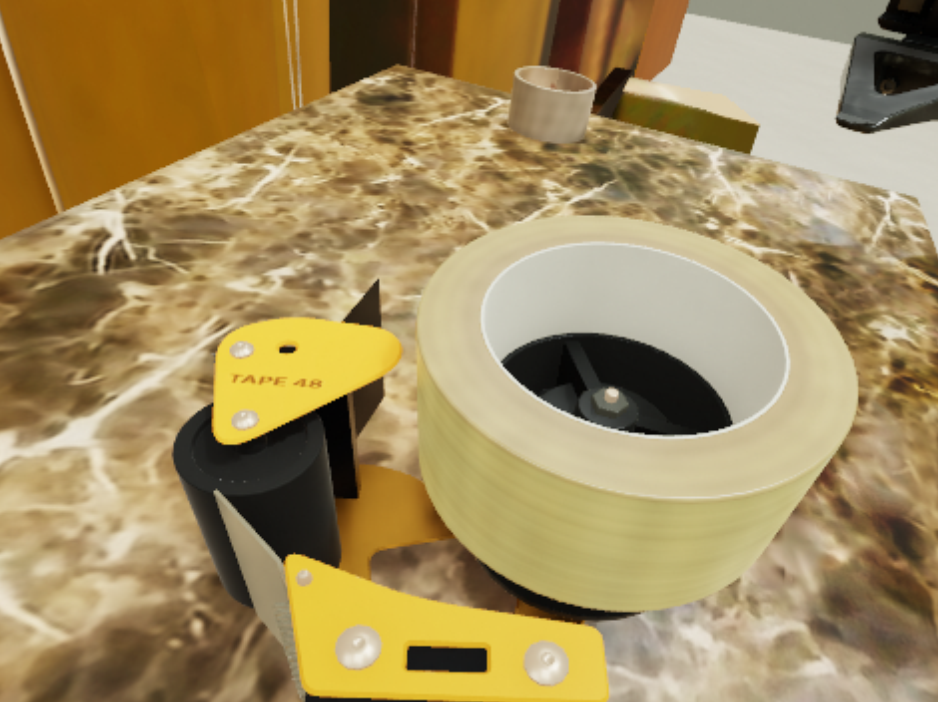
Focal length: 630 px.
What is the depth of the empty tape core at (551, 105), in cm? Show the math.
Physical span: about 8.1 cm
Edge pixels: (511, 97), (590, 113)
Span in the image = sqrt((590 - 511)^2 + (113 - 97)^2) = 81 px
Depth = focal length * physical span / span in the image = 630 * 8.1 / 81 = 63.0 cm
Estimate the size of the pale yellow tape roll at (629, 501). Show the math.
Physical span: about 10.1 cm
Edge pixels: (417, 413), (855, 413)
Span in the image = 855 - 417 = 438 px
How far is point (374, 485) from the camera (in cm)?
22.5
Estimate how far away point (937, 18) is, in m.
0.253
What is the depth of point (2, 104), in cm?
58.5
